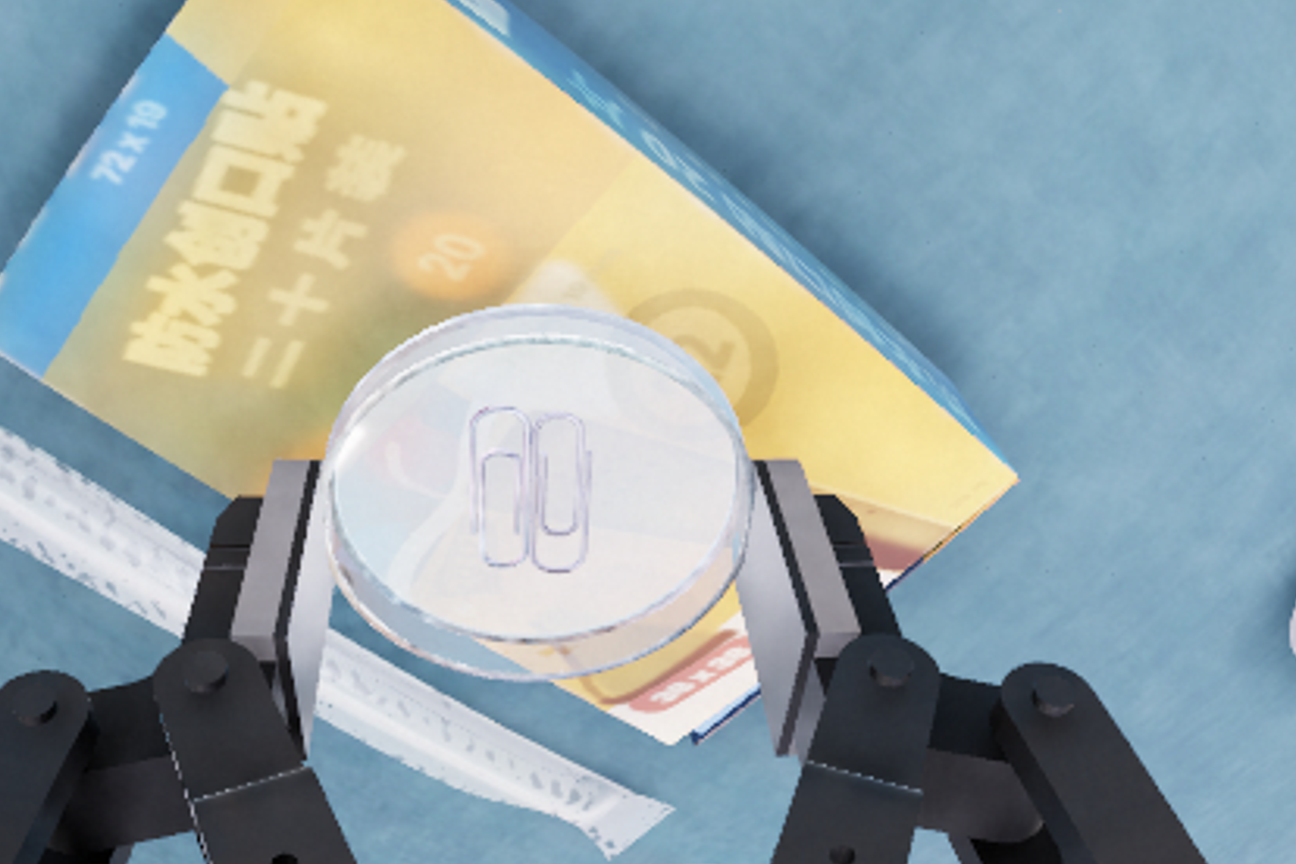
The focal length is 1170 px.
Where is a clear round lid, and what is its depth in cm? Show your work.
Location: (640, 405)
Endpoints: (319, 493), (754, 493)
Size in the image = 754 - 319 = 435 px
Physical size ≈ 6.2 cm
Distance from the camera = focal length · physical size / size in the image = 1170 · 6.2 / 435 = 16.7 cm
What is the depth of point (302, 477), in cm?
15.3
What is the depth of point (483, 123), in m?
0.15
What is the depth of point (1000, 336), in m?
0.20
